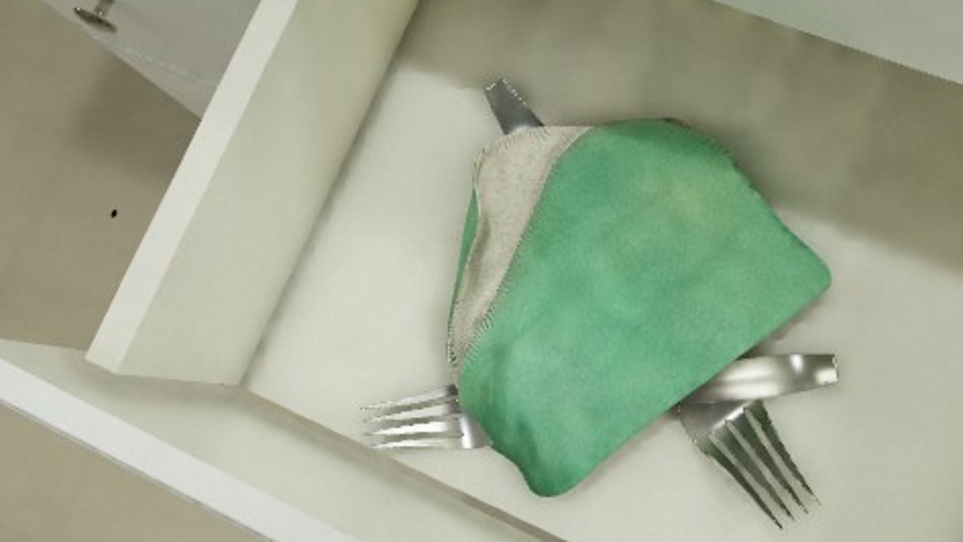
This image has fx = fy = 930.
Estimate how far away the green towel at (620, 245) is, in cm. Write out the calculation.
Actual size ≈ 13.9 cm
Endpoints: (452, 377), (734, 157)
Size in pixels = √((734 - 452)² + (377 - 157)²) = 358 px
Distance from the camera = focal length × actual size / size in pixels = 930 × 13.9 / 358 = 36.1 cm
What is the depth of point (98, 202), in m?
1.224
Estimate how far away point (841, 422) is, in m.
0.355
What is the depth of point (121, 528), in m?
1.134
